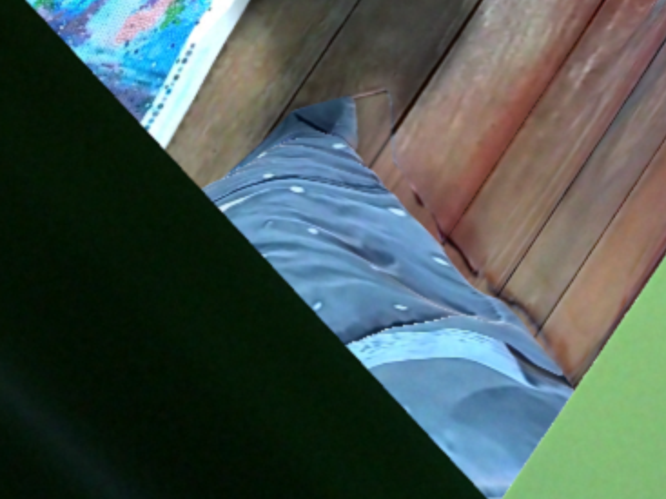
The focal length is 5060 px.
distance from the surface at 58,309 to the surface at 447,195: 1.15 metres
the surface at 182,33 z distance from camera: 3.26 metres
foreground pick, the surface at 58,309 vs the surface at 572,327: The surface at 58,309
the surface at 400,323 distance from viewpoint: 2.91 metres
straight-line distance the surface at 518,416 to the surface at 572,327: 0.14 metres
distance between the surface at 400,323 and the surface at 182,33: 0.41 metres
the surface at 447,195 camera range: 3.09 metres
